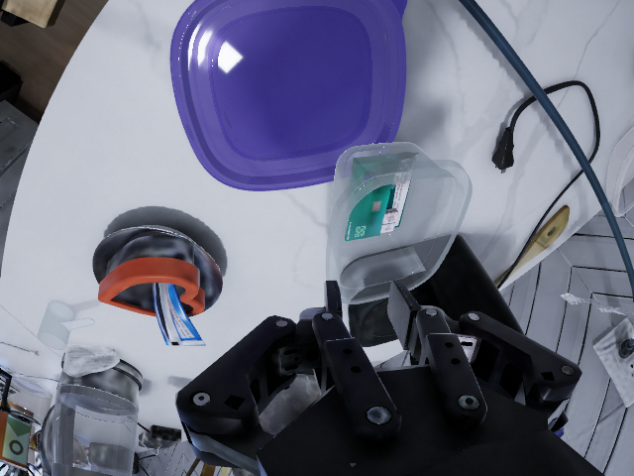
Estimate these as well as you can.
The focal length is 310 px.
Measure how much further back the little measuring cup at (x=63, y=316) is relative to the power cable at (x=533, y=85). Measure in cm. Round it.
=> Relative to the camera, the little measuring cup at (x=63, y=316) is deeper than the power cable at (x=533, y=85) by 13 cm.
How much distance separates the camera from the glass container at (x=76, y=443)? Measure in cm. Round it.
=> Measured from the camera, the glass container at (x=76, y=443) is 27 cm away.
Say the depth of the clear container at (x=362, y=281). Measure in cm. Round it.
=> The distance from the camera to the clear container at (x=362, y=281) is 30 cm.
Point (x=70, y=1) or point (x=155, y=323), farther from camera?
=> Between point (x=70, y=1) and point (x=155, y=323), the greater distance from the camera belongs to point (x=70, y=1).
